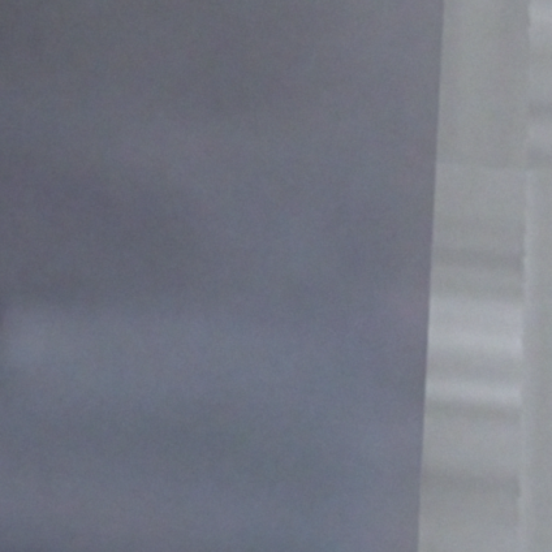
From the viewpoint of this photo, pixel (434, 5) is 118 centimetres away.
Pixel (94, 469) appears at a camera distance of 101 centimetres.
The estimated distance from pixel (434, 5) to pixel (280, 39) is 7 centimetres.
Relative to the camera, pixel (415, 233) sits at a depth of 110 centimetres.
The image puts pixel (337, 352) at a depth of 106 centimetres.
